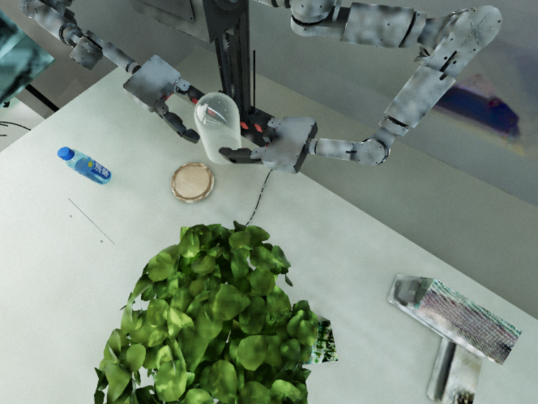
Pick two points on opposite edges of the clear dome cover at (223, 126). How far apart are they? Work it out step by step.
Physical size ≈ 14.0 cm
Opposite edges: (200, 134), (239, 121)
Size in the image = √((239 - 200)² + (134 - 121)²) = 41 px
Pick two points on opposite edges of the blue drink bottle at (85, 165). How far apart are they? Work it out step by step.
Physical size ≈ 16.8 cm
Opposite edges: (72, 158), (110, 180)
Size in the image = √((110 - 72)² + (180 - 158)²) = 44 px
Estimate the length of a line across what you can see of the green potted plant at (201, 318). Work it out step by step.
Physical size ≈ 43.1 cm
Opposite edges: (121, 318), (317, 318)
Size in the image = 317 - 121 = 196 px
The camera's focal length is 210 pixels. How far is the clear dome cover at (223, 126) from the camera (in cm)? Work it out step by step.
Distance = focal length × physical size / size in the image = 210 × 14.0 / 41 = 71.7 cm
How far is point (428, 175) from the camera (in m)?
1.623
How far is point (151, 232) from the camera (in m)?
0.769
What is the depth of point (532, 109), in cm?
112.7
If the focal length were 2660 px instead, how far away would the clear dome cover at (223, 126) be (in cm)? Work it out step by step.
Distance = focal length × physical size / size in the image = 2660 × 14.0 / 41 = 908.3 cm
